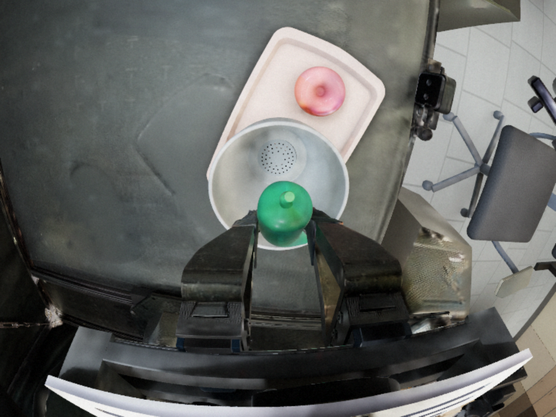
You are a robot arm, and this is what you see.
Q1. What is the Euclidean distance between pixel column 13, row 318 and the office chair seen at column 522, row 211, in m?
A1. Measured point to point, pixel column 13, row 318 and the office chair seen at column 522, row 211 are 1.683 m apart.

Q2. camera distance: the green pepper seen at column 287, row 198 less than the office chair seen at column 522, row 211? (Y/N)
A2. Y.

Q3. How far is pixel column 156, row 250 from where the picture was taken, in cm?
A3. Pixel column 156, row 250 sits 39.5 cm from the camera.

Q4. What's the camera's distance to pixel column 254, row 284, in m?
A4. Pixel column 254, row 284 has a depth from the camera of 0.428 m.

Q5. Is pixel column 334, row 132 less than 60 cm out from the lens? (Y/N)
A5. Y.

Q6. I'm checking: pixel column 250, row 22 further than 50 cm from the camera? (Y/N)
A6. N.

